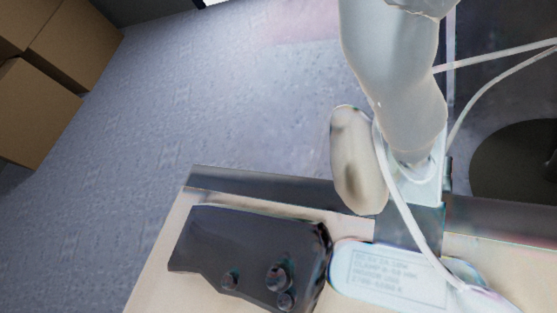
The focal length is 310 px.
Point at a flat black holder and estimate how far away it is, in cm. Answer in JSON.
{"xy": [285, 270], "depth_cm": 16.5}
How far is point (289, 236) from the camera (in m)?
0.179
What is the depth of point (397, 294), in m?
0.150
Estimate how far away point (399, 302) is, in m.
0.148
